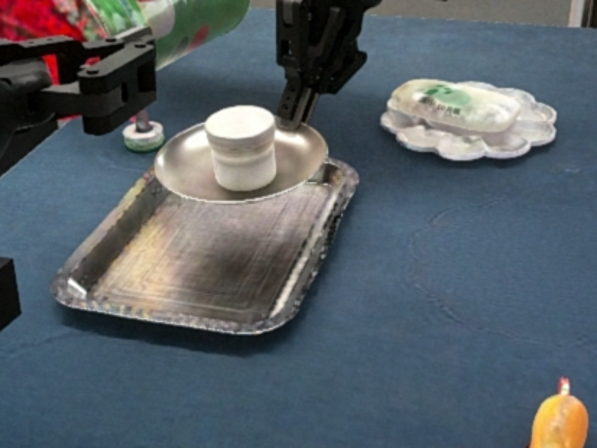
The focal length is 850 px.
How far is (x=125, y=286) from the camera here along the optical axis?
639mm

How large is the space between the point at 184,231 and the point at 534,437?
0.35 m

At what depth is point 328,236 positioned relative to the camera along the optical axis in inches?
25.99

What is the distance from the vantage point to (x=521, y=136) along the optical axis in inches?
32.39

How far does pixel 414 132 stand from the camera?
829mm

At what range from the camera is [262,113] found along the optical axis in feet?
2.15

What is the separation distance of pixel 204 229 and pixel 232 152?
0.10 m

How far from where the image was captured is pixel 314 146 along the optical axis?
2.282ft

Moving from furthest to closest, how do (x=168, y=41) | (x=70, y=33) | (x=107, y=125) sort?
(x=168, y=41) > (x=70, y=33) > (x=107, y=125)

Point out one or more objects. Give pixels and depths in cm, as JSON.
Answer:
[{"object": "small metal plate", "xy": [185, 175], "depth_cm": 68.4}, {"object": "small white tub", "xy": [247, 177], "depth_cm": 64.8}]

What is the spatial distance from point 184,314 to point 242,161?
0.12 m

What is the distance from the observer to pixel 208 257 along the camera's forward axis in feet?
2.19

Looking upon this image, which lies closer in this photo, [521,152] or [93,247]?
[93,247]

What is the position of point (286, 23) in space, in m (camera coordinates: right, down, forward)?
(-0.009, -0.162, 0.687)

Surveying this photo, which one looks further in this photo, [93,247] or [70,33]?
[93,247]

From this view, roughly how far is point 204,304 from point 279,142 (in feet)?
0.56

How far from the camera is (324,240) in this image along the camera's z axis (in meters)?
0.66

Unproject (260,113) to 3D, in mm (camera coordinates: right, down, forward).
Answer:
(-29, -85, 655)
